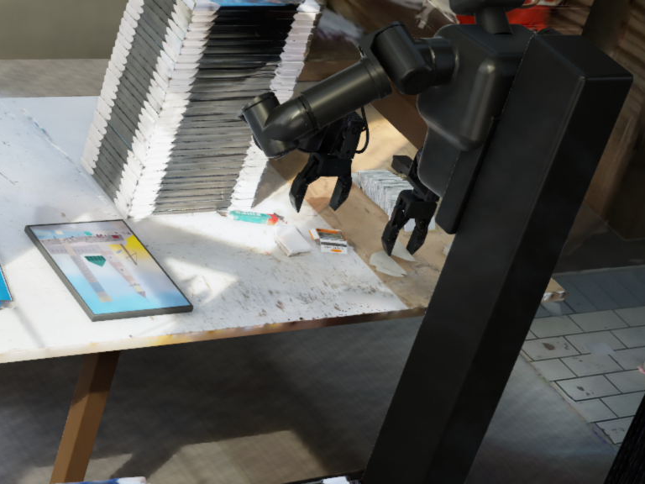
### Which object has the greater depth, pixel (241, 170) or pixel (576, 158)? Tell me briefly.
Pixel (241, 170) lies farther out.

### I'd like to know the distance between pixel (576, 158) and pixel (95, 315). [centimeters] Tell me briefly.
Best guess: 105 centimeters.

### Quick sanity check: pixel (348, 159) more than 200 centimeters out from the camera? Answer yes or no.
yes

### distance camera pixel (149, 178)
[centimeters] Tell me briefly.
Approximately 425 centimeters.

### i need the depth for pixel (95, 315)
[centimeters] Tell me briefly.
Pixel (95, 315) sits about 389 centimeters away.

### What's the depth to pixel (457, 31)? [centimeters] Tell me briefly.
384 centimeters.

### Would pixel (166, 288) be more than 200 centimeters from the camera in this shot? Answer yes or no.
yes

